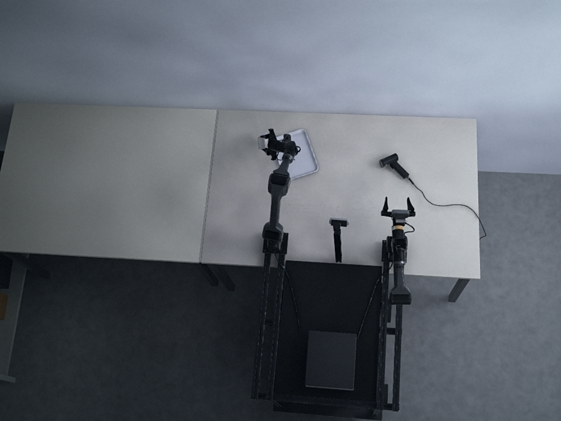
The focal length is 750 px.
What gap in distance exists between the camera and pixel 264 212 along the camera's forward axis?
3.899 m

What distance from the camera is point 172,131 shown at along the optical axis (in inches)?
161.22

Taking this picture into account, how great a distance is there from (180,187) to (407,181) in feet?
3.940

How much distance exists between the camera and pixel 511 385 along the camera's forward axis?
13.894ft

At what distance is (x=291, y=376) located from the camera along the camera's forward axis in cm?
361.7

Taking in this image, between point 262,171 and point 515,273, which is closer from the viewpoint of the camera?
point 262,171

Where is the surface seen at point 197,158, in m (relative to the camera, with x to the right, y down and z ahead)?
(-0.448, -0.282, 4.031)

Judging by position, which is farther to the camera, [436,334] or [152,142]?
[436,334]

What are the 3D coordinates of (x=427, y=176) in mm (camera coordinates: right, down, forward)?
(765, -178, 3881)

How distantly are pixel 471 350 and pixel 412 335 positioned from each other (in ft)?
1.132

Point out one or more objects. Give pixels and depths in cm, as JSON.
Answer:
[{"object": "black barcode scanner", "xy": [394, 163], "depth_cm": 386.5}]

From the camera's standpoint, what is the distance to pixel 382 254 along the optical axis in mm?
3733

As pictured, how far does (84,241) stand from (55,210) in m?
0.250

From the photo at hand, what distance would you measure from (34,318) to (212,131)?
1.676 m

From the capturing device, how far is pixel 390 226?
3.815 meters

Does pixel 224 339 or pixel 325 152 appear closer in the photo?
pixel 325 152

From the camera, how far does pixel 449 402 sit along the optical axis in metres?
4.235

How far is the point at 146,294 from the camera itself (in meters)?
4.595
